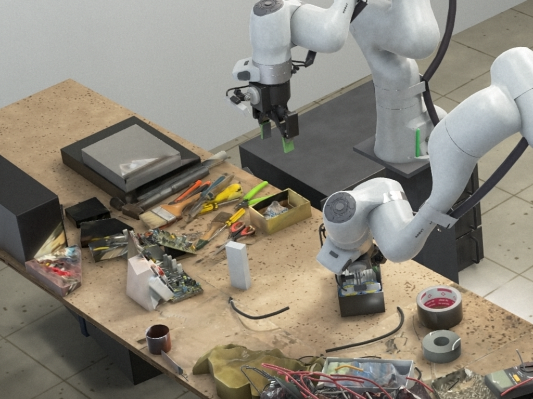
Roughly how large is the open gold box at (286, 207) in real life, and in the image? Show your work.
Real size ≈ 13.8 cm
Edges: (252, 223), (306, 199)
Size in the image = √((306 − 252)² + (223 − 199)²) = 59 px
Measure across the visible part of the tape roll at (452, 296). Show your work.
Real size ≈ 9.7 cm
Edges: (417, 309), (462, 305)
Size in the image = √((462 − 417)² + (309 − 305)²) = 45 px
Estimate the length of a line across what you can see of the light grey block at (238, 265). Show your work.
Real size ≈ 4.6 cm
Edges: (228, 267), (248, 264)
Size in the image = √((248 − 228)² + (267 − 264)²) = 20 px
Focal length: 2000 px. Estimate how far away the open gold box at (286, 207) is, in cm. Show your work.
Distance = focal length × real size / size in the image = 2000 × 13.8 / 59 = 467.8 cm
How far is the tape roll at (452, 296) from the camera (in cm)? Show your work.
Distance = focal length × real size / size in the image = 2000 × 9.7 / 45 = 431.1 cm
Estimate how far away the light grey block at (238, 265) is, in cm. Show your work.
Distance = focal length × real size / size in the image = 2000 × 4.6 / 20 = 460.0 cm
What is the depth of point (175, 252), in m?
4.617
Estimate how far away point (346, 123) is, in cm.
569.0
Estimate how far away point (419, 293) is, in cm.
430.9
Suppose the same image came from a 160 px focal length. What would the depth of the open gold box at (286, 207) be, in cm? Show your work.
Distance = focal length × real size / size in the image = 160 × 13.8 / 59 = 37.4 cm
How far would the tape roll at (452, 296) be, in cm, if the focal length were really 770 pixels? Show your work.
Distance = focal length × real size / size in the image = 770 × 9.7 / 45 = 166.0 cm
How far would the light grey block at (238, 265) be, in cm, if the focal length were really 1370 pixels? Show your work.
Distance = focal length × real size / size in the image = 1370 × 4.6 / 20 = 315.1 cm
